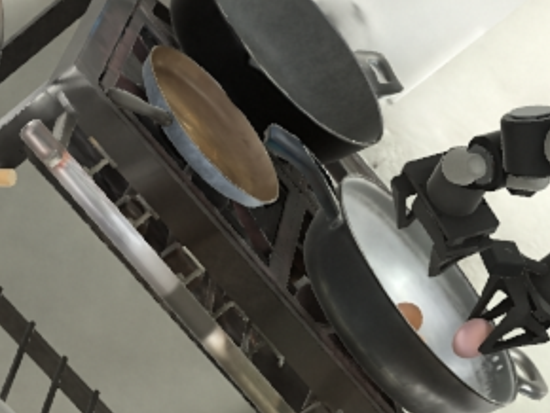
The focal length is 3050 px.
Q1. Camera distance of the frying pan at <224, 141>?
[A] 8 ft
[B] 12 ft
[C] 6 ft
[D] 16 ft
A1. B

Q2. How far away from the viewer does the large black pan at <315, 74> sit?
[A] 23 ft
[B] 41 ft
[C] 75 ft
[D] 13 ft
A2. D

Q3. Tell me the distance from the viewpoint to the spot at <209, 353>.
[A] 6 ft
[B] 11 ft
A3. B

